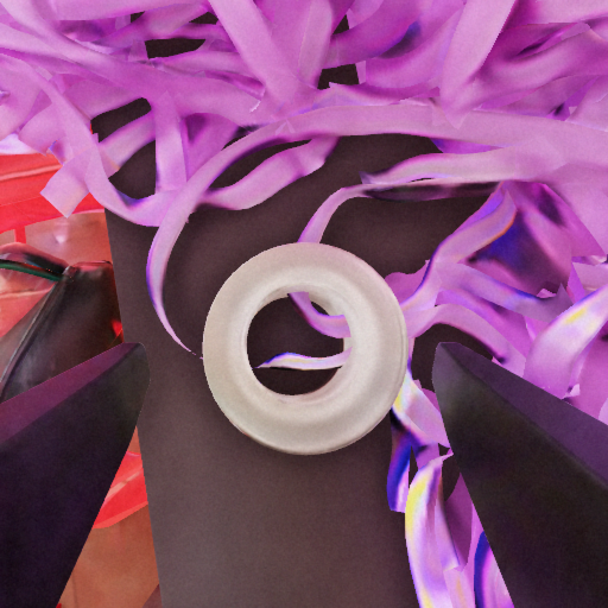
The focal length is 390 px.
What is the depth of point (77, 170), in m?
0.115
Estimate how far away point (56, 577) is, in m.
0.060
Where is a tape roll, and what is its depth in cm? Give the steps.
Position in the image: (353, 291)
Opposite edges: (305, 242), (305, 454)
Size in the image = 454 - 242 = 212 px
Physical size: about 4.9 cm
Distance = focal length * physical size / size in the image = 390 * 4.9 / 212 = 9.0 cm
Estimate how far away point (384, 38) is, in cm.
9.5
